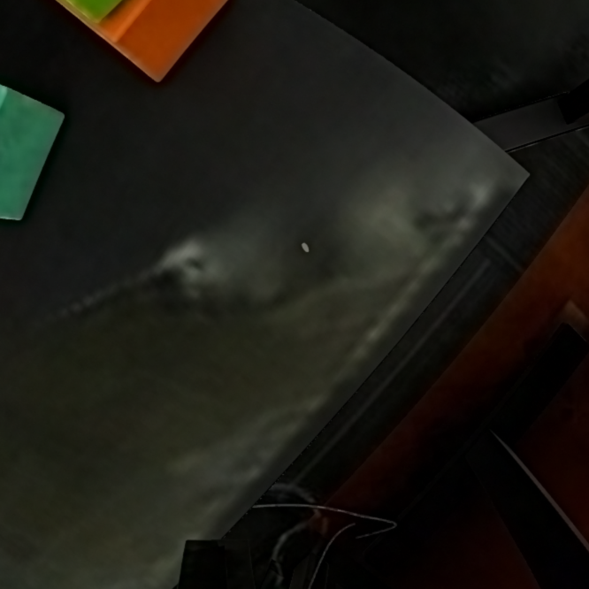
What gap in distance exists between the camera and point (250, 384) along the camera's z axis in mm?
255

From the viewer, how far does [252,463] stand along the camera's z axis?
257 mm

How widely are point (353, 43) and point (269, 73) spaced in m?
0.04

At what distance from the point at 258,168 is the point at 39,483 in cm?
20.4

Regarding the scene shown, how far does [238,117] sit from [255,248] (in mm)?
62

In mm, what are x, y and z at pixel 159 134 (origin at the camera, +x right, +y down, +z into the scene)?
(-62, -77, 251)

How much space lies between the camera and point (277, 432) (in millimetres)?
255

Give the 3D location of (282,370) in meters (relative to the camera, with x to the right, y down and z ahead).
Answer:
(-0.005, 0.035, 0.253)

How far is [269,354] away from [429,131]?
12.7 cm

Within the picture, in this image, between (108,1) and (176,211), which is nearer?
(108,1)

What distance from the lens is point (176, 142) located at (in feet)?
0.82

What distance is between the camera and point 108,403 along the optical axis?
26.1cm

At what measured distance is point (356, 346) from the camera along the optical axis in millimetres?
250

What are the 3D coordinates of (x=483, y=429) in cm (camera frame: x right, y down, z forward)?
(35.4, 23.8, 96.1)

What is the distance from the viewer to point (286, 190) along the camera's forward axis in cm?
24.8

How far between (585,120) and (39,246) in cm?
91.3

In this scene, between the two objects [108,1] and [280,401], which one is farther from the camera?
[280,401]

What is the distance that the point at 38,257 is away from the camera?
0.26m

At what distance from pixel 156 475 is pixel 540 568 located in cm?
51.4

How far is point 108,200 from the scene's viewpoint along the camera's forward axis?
25.5 centimetres
